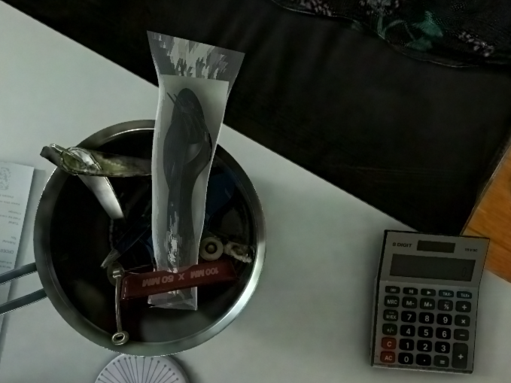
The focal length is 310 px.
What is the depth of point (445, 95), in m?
0.554
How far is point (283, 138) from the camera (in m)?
0.550
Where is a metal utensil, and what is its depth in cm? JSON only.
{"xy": [75, 163], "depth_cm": 21.8}
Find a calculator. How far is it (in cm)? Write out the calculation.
Location: (433, 299)
Endpoints: (423, 370), (434, 233)
Apparent size = sqrt((434 - 423)**2 + (370 - 233)**2) = 137 px
Real size ~ 13.9 cm
Distance from the camera = focal length * real size / apparent size = 310 * 13.9 / 137 = 31.5 cm
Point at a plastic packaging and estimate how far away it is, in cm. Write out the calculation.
Location: (179, 149)
Endpoints: (152, 237), (196, 42)
Apparent size = sqrt((196 - 152)**2 + (237 - 42)**2) = 200 px
Real size ~ 14.9 cm
Distance from the camera = focal length * real size / apparent size = 310 * 14.9 / 200 = 23.1 cm
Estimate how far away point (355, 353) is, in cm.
32.5
